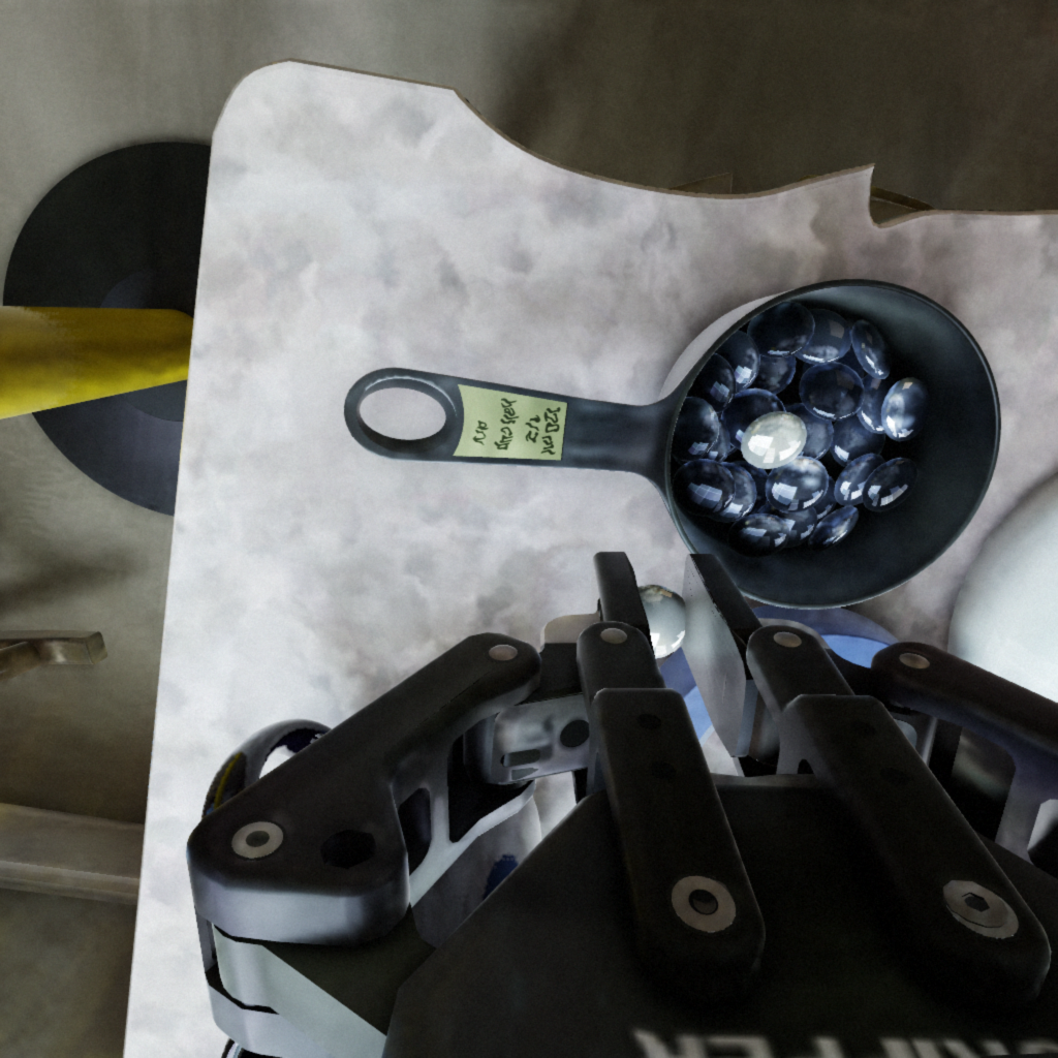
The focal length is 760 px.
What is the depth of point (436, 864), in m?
0.107
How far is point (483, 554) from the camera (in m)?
0.238
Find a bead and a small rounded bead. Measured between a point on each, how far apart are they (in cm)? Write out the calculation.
Bead: at (876, 355), depth ~ 20.4 cm
Small rounded bead: at (764, 445), depth ~ 20.3 cm
Difference in the image plane ~ 3.9 cm
Depth difference = 20.4 - 20.3 = 0.1 cm
Straight-line distance = sqrt(difference in the image plane**2 + depth difference**2) = sqrt(3.9**2 + 0.1**2) = 3.9 cm
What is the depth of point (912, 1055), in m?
0.063
